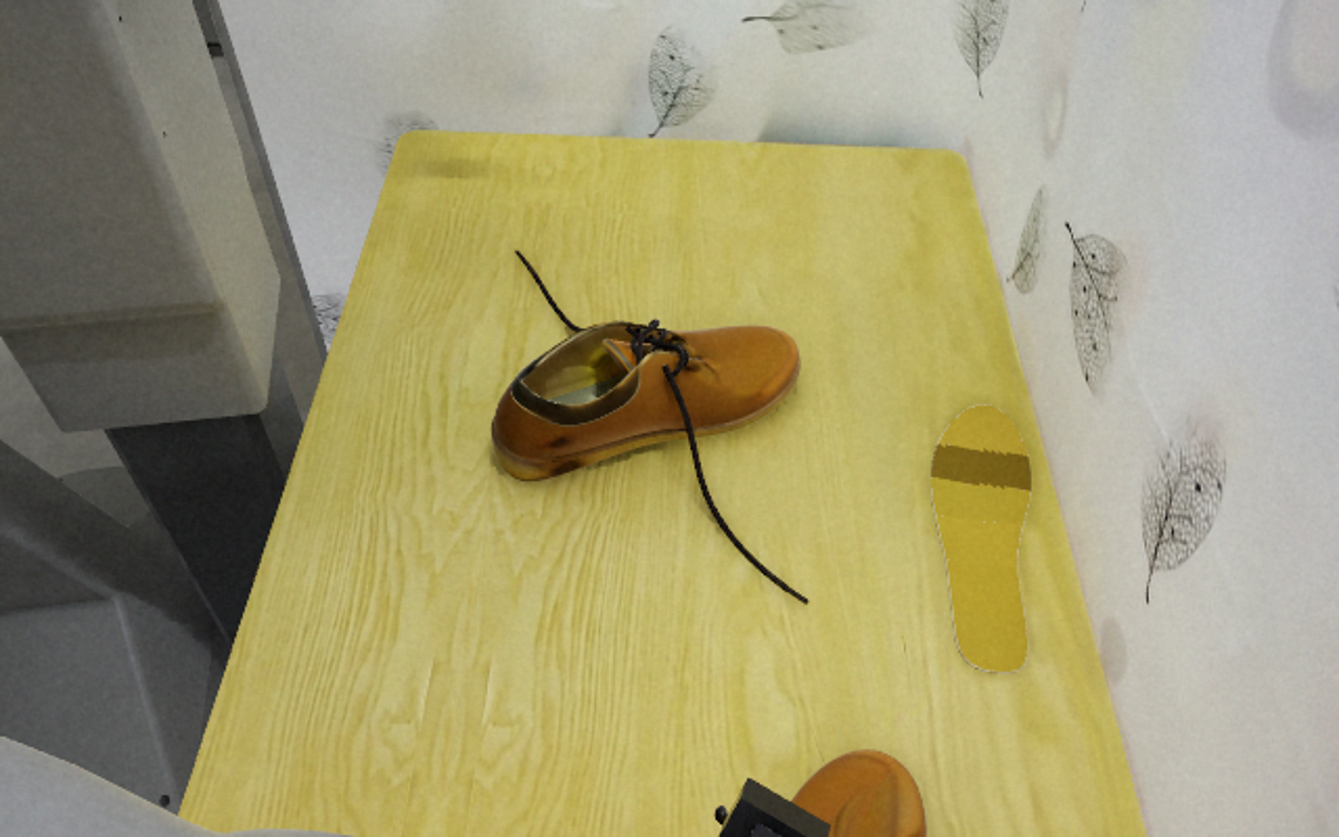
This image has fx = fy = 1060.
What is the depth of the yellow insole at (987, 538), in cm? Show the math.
Physical size ≈ 6.1 cm
Endpoints: (939, 538), (1020, 538)
Apparent size = 1020 - 939 = 81 px
Distance = focal length * physical size / apparent size = 1060 * 6.1 / 81 = 79.8 cm
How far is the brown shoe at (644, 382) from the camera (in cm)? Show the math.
Physical size ≈ 25.8 cm
Endpoints: (491, 422), (795, 343)
Apparent size = sqrt((795 - 491)^2 + (422 - 343)^2) = 314 px
Distance = focal length * physical size / apparent size = 1060 * 25.8 / 314 = 87.1 cm
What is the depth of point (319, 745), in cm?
68.2
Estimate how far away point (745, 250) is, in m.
1.015
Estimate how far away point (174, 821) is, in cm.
27.3
